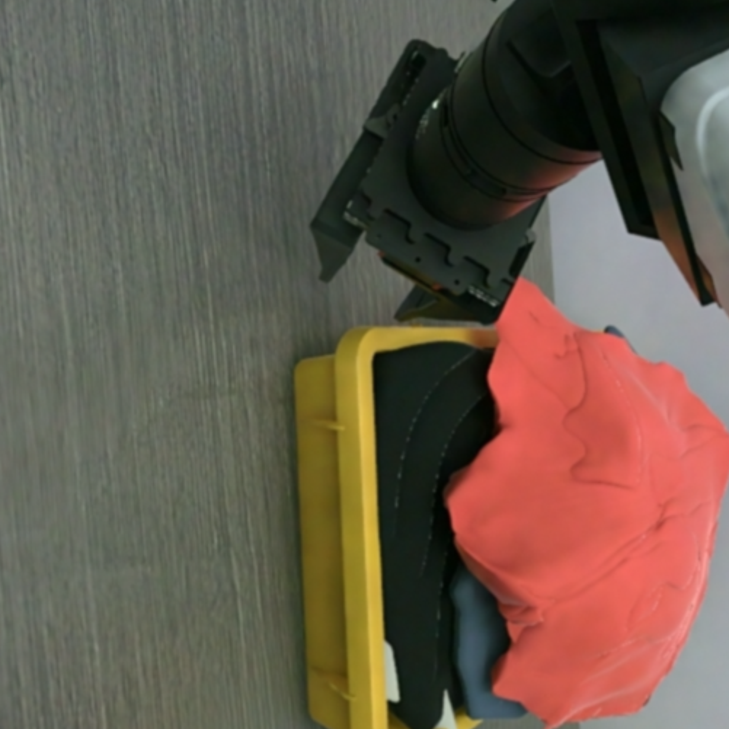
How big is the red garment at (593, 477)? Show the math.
Physical span ≈ 23.1 cm
Edge pixels: (524, 707), (632, 350)
Span in the image = √((632 − 524)² + (707 − 350)²) = 373 px
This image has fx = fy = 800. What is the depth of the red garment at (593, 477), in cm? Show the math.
Distance = focal length × physical span ÷ span in the image = 800 × 23.1 ÷ 373 = 49.5 cm
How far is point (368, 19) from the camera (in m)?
0.537
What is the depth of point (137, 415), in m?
0.379
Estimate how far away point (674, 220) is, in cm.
19.9
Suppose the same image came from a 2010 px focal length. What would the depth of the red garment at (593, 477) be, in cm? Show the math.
Distance = focal length × physical span ÷ span in the image = 2010 × 23.1 ÷ 373 = 124.5 cm
